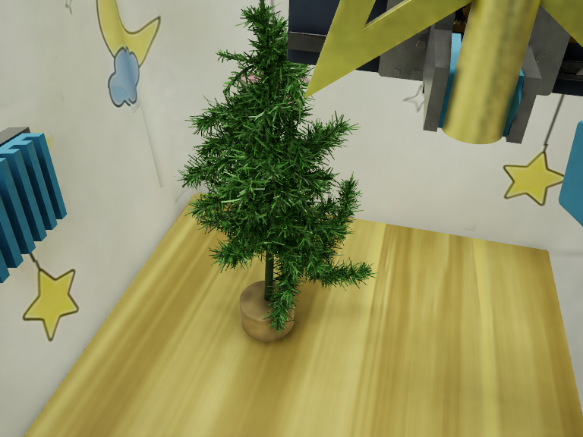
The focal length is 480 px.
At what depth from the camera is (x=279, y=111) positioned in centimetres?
47.1

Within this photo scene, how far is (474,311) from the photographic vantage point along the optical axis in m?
0.691

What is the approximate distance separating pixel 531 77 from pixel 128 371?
0.606 meters

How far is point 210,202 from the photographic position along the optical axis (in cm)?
52.7

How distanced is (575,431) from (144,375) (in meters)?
0.513

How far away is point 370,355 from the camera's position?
632 mm

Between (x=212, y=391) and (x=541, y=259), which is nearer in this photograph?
(x=212, y=391)

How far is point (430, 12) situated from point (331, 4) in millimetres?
112

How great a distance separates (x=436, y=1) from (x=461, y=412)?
56.1cm

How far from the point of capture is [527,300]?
707mm

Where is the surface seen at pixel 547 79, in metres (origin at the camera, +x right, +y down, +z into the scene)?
(0.101, -0.055, 0.191)

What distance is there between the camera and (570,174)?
0.084 meters

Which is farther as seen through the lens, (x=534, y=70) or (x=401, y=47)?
(x=401, y=47)

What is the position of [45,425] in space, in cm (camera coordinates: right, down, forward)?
(-28.3, 23.8, 55.5)

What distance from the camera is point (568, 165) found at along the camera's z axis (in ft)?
0.277

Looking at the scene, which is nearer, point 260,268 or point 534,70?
point 534,70

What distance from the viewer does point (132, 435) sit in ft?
1.791

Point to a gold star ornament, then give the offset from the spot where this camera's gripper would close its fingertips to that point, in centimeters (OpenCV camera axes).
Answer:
(491, 73), offset (4.4, -2.5, 2.5)
